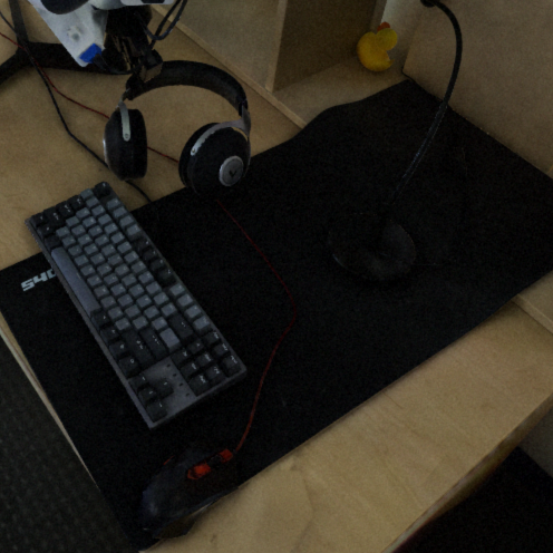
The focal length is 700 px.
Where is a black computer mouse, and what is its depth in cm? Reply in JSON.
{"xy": [205, 468], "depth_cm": 73.0}
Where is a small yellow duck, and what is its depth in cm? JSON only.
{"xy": [376, 58], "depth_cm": 122.7}
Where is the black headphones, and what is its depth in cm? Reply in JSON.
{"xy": [225, 163], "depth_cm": 95.1}
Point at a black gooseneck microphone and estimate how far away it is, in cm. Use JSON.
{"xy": [349, 262], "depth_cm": 93.6}
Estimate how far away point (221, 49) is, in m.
1.275
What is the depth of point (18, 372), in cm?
167.1
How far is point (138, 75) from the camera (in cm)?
100.3
